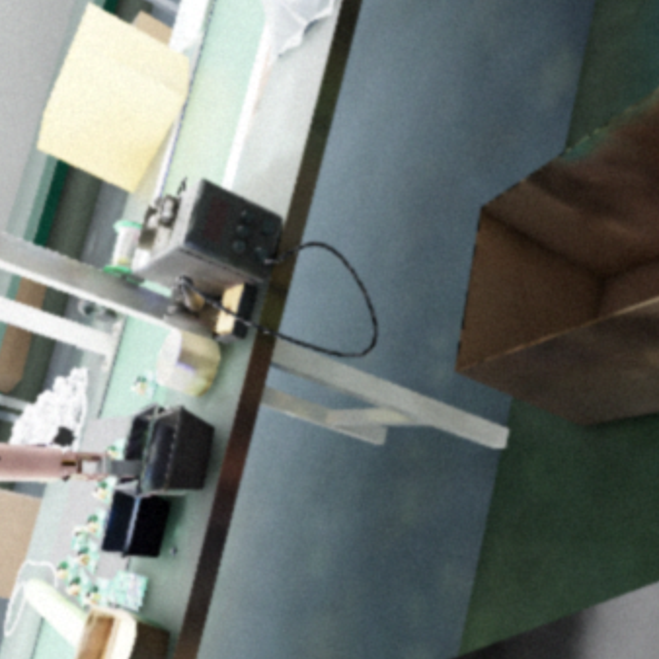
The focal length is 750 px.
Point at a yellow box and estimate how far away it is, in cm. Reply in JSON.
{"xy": [110, 80], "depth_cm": 154.1}
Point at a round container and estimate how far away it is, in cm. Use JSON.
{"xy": [184, 351], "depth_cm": 101.4}
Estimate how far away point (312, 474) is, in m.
2.115
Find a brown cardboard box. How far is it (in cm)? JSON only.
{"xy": [116, 638], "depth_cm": 108.2}
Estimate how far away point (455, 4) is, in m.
2.147
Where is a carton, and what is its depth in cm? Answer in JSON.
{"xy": [589, 301], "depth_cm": 138.9}
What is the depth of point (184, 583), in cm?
94.3
